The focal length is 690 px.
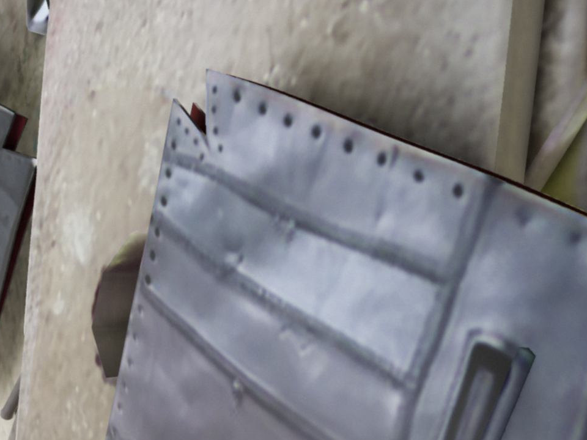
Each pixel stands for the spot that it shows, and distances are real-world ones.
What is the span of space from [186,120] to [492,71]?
96 mm

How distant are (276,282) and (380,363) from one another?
4.1 centimetres

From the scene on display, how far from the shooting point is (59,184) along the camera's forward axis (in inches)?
12.65

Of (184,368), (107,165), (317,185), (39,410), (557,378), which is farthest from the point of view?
(39,410)

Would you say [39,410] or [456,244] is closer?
[456,244]

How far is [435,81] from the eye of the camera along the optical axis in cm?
18.9

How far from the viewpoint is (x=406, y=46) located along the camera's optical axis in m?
0.20

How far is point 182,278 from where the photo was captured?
0.732 feet

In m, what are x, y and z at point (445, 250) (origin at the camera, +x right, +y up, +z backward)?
(0.033, -0.007, -0.151)

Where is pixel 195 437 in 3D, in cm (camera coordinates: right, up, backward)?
(-3.1, -6.8, -21.5)

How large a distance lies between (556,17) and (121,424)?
19.5cm

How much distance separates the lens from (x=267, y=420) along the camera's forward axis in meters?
0.19

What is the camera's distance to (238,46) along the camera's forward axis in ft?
0.80

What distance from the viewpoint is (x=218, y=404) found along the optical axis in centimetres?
20.7

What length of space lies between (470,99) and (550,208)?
55 millimetres

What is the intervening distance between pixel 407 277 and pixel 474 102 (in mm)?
54

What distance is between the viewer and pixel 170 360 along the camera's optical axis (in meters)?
0.23

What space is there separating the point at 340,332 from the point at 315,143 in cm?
4.9

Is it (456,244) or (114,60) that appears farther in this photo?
(114,60)

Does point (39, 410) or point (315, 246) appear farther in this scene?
point (39, 410)

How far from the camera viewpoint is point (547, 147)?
0.19 meters

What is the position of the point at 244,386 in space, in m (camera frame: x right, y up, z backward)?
(-0.014, -0.048, -0.199)

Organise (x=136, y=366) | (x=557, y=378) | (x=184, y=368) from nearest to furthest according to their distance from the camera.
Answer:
(x=557, y=378)
(x=184, y=368)
(x=136, y=366)
